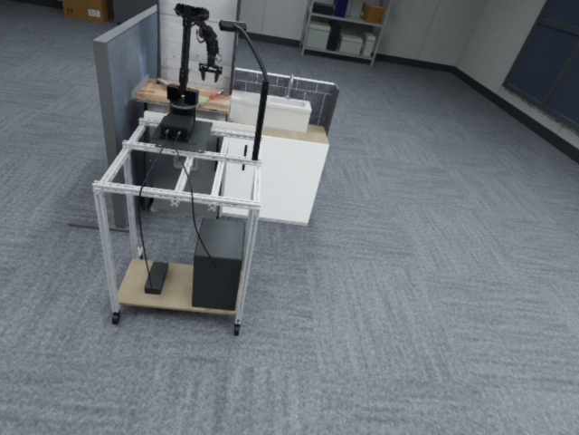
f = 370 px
Prompt: Report the depth value at pixel (372, 256).
Response: 6.2 ft.

Prompt: how far away is pixel (180, 140) from the camera in this shot
Response: 4.0 ft.

Prompt: Depth check: which is nearer the camera, pixel (212, 32) or pixel (32, 165)?
Response: Pixel (212, 32).

Prompt: What's the camera's distance to pixel (218, 293)?
Response: 4.2 ft.

Prompt: Can you tell how far pixel (39, 431) is from the camera?
Response: 3.3 ft.

Prompt: Compute the depth of pixel (21, 152) in camera coordinates.
Response: 6.7 ft.

